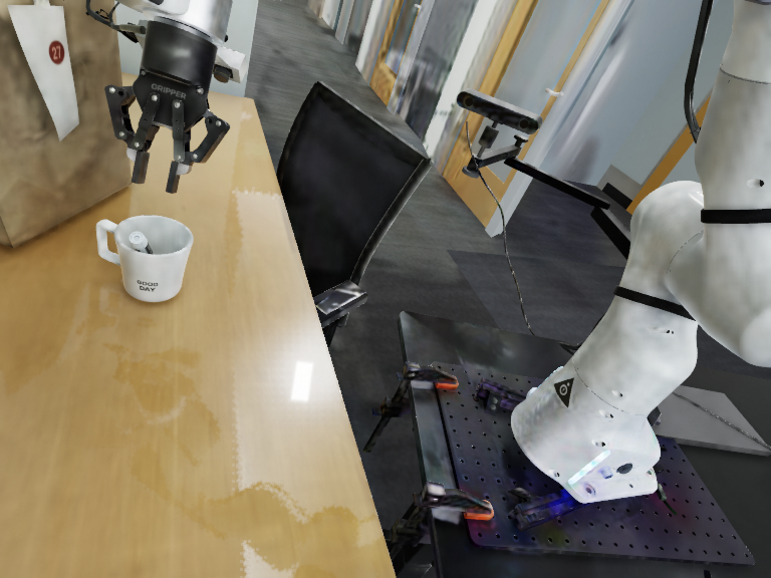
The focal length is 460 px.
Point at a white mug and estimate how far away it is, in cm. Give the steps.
Location: (140, 281)
Endpoints: (142, 215), (151, 301)
Size in the image = √((151 - 142)² + (301 - 215)²) = 86 px
Real size ≈ 11.8 cm
Depth = focal length × real size / size in the image = 460 × 11.8 / 86 = 63.1 cm
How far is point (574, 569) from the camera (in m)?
0.59
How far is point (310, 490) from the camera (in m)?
0.50
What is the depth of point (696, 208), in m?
0.49
